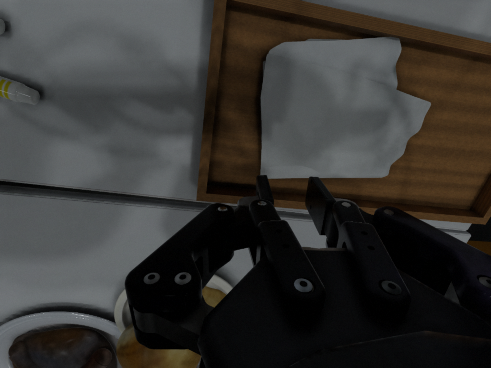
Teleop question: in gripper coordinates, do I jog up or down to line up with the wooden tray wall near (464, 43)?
up

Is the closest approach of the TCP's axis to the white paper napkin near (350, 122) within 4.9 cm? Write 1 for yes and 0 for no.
0

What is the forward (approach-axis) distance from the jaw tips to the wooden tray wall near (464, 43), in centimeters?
6.7 cm

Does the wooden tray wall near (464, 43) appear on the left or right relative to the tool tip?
right

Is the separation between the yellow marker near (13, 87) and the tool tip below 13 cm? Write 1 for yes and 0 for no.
0

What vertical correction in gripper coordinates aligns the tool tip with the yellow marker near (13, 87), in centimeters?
up by 6.0 cm

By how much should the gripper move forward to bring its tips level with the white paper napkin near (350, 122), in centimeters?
6.5 cm

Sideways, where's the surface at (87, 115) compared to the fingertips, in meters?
left by 0.157 m

